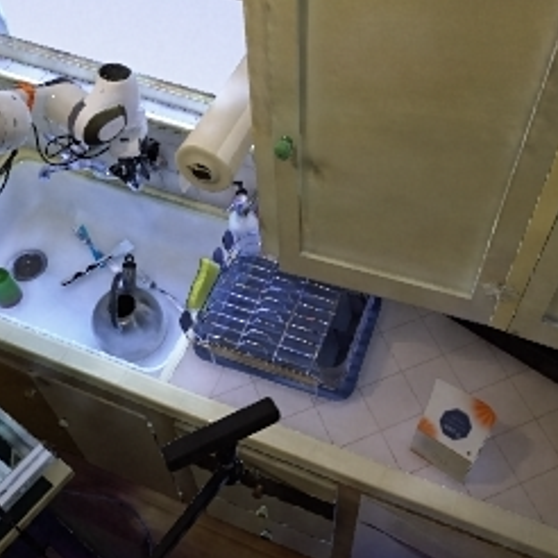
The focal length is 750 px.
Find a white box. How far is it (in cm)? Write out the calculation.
Position in the image: (454, 436)
Opposite edges: (421, 415), (482, 448)
Size in pixels = sqrt((482 - 421)^2 + (448 - 415)^2) = 69 px
True size: about 13.2 cm
Depth = focal length * true size / size in pixels = 750 * 13.2 / 69 = 143.5 cm
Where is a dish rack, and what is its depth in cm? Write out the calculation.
Position in the image: (280, 316)
Opposite edges: (212, 288), (362, 363)
Size in pixels = sqrt((362 - 212)^2 + (363 - 288)^2) = 168 px
True size: about 41.4 cm
Depth = focal length * true size / size in pixels = 750 * 41.4 / 168 = 184.8 cm
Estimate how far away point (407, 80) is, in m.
1.022
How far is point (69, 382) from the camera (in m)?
1.858
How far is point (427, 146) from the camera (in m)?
1.108
